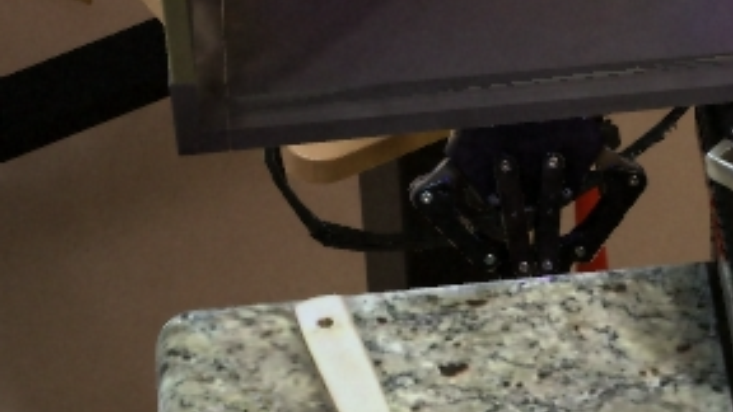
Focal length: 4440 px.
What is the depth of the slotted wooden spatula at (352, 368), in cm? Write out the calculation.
True size ~ 2.8 cm
Endpoints: (320, 382), (371, 361)
Apparent size = sqrt((371 - 320)**2 + (382 - 361)**2) = 55 px
Depth = focal length * true size / apparent size = 4440 * 2.8 / 55 = 226.0 cm
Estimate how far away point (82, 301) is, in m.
3.572
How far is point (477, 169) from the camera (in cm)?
234.8
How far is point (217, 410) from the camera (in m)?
2.209
